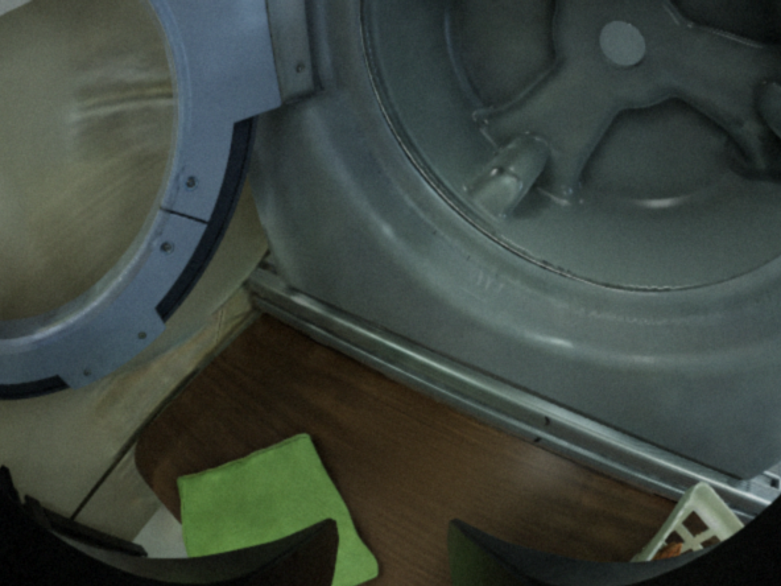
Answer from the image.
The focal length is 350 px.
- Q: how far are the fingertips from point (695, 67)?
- 10.0 inches
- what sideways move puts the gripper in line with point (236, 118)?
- 2.7 inches left
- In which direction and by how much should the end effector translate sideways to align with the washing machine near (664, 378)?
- 4.9 inches right
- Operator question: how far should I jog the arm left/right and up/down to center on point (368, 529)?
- 0.6 inches left / 2.9 inches down
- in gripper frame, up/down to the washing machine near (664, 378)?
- 1.1 inches up
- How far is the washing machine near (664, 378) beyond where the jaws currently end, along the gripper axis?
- 1.6 inches
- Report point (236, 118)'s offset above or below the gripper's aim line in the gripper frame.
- 5.4 inches up
